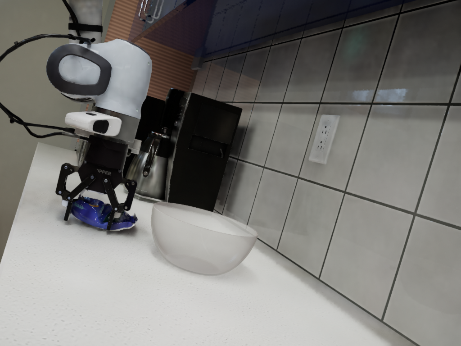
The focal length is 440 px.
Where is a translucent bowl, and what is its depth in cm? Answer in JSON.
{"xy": [205, 242], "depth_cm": 70.8}
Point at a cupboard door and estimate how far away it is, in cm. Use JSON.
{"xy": [165, 11], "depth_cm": 138.4}
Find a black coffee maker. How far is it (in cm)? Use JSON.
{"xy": [200, 137], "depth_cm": 138.3}
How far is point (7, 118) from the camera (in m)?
2.123
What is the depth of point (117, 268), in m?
0.666
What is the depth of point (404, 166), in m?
0.828
